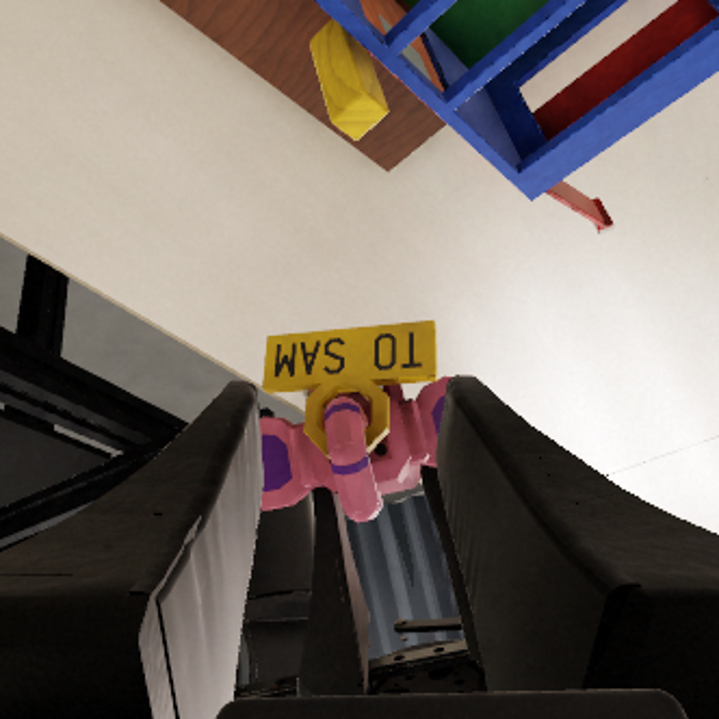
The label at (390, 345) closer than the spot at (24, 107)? Yes
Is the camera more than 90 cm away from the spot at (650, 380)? No
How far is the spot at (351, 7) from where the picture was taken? Approx. 15.2 cm
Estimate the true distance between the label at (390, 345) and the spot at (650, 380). Approx. 43.9 cm
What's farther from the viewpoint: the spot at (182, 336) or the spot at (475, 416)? The spot at (182, 336)
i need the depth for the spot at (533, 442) Approx. 9.3 cm
